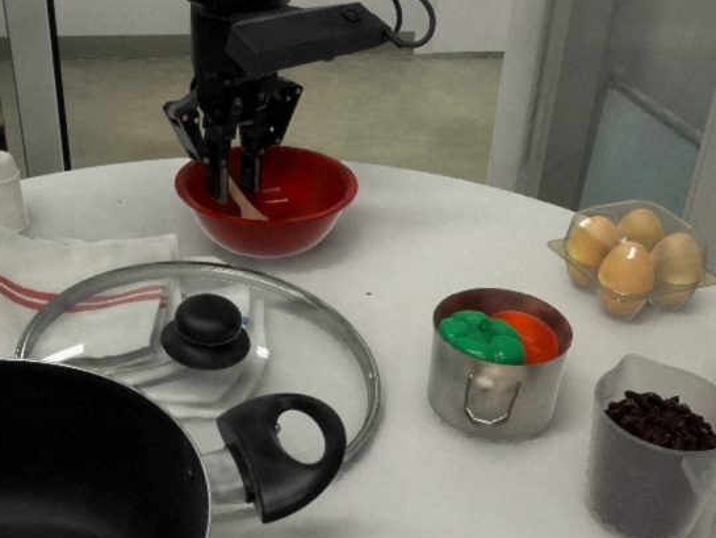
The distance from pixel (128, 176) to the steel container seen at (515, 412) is 51.2 centimeters.
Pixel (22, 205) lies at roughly 84.3 centimeters from the camera.
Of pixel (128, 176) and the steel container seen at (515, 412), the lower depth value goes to the steel container seen at (515, 412).
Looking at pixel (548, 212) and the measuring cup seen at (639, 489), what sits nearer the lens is the measuring cup seen at (639, 489).
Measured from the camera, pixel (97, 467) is 53.8 centimeters away.
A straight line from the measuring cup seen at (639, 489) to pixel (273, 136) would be 45.9 centimeters long.
